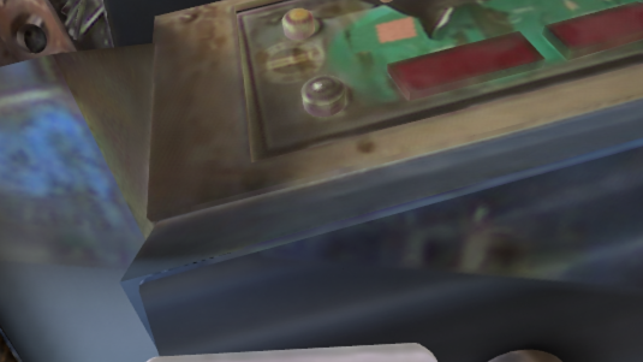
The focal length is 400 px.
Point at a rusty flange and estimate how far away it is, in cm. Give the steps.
Pixel: (15, 18)
Opposite edges: (7, 44), (53, 7)
Size in pixels = √((53 − 7)² + (44 − 7)²) = 59 px
Real size ≈ 4.3 cm
Distance from the camera = focal length × real size / size in pixels = 400 × 4.3 / 59 = 29.2 cm
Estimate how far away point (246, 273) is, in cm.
10.2
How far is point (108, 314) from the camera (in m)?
0.131
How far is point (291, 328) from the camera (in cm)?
11.1
